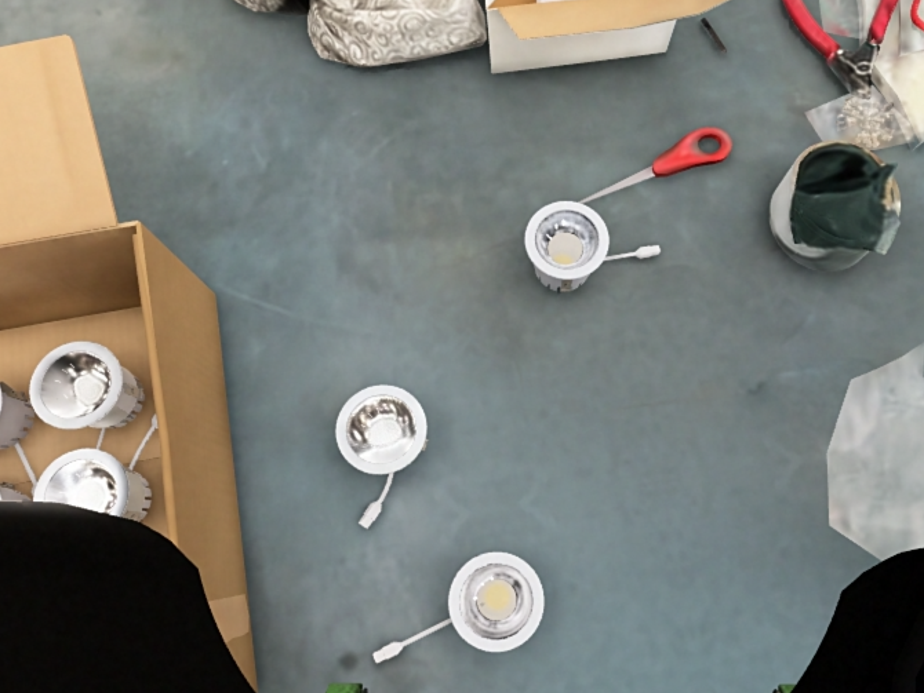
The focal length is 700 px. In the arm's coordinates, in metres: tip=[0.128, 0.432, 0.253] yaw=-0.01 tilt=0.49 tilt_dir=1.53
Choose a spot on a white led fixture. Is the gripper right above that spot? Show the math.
White led fixture: pixel (497, 611)
Spot straight below the gripper: (528, 598)
Offset right in the picture: about -0.022 m
Offset up in the picture: about -0.009 m
Picture right, in the arm's axes = (cos(yaw), sin(yaw)) = (cos(-0.01), sin(-0.01)) = (1.000, -0.010)
Picture up, in the arm's axes = (-sin(yaw), cos(yaw)) = (0.010, 1.000)
Move = offset right * picture right + offset up * picture up = -0.022 * (1.000, -0.010) + (-0.009) * (0.010, 1.000) = (-0.022, -0.009) m
New position = tip + move = (0.128, 0.432) + (-0.022, -0.009) = (0.106, 0.423) m
Length of the move = sqrt((-0.022)^2 + (-0.009)^2) = 0.024 m
Lined up (within 0.02 m)? 0.024 >= 0.02, so no
